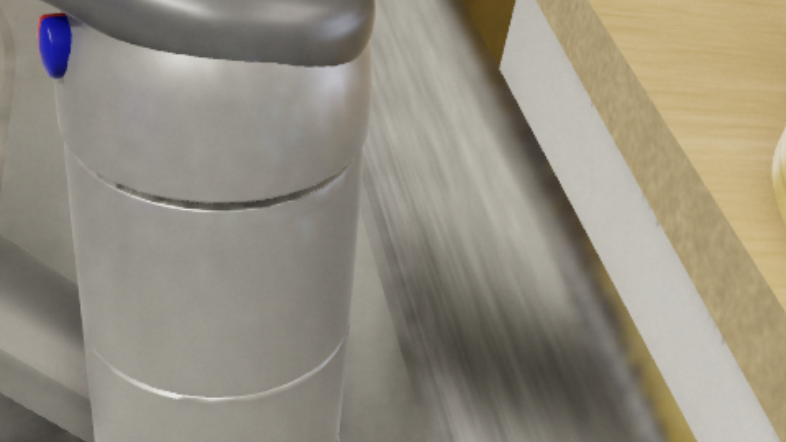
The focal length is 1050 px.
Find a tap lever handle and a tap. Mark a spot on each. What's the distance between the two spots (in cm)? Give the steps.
Tap lever handle: pixel (205, 2), depth ≈ 12.7 cm
Tap: pixel (232, 151), depth ≈ 13.3 cm
Offset across the image ≈ 1.8 cm
Depth offset = 13.3 - 12.7 = 0.6 cm
Total distance = √(offset across the image² + depth offset²) = √(1.8² + 0.6²) = 1.9 cm
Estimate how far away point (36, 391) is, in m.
0.177
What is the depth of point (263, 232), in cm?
14.3
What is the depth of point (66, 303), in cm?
18.4
